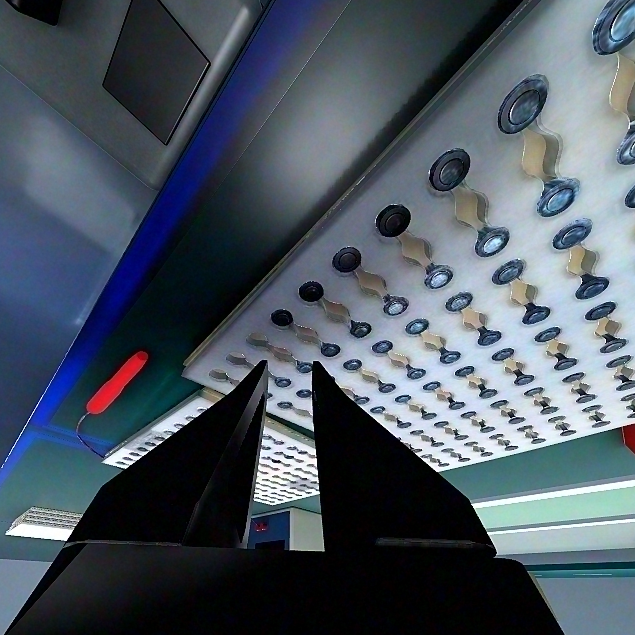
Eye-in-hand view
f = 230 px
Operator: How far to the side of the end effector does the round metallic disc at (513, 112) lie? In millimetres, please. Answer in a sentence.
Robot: Lining my fingers up with the round metallic disc at (513, 112) takes a sideways move of 67 mm right.
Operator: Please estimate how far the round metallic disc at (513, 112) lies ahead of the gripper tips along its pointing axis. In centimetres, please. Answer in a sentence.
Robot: Only counting the approach direction, the round metallic disc at (513, 112) is forward of the fingertip plane by 0.6 cm.
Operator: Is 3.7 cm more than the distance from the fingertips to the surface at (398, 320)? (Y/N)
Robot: N.
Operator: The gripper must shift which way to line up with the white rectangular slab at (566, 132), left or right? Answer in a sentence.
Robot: From the hand's current position, the white rectangular slab at (566, 132) is to the right.
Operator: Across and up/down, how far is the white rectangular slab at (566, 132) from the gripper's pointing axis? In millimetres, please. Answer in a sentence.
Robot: The alignment correction needed for the white rectangular slab at (566, 132) in the gripper's own frame is 88 mm right and 95 mm up.
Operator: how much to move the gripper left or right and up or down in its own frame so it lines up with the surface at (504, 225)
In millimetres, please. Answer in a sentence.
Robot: The sideways and vertical offset from the gripper's axis to the surface at (504, 225) is 85 mm right and 66 mm up.
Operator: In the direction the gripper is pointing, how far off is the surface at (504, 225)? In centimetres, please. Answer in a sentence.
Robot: Moving straight along its axis, the tool tip reaches the level of the surface at (504, 225) after 1.3 cm.
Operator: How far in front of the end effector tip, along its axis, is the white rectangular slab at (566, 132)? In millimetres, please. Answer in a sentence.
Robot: The fingertips would draw level with the white rectangular slab at (566, 132) after a forward move of 8 mm.
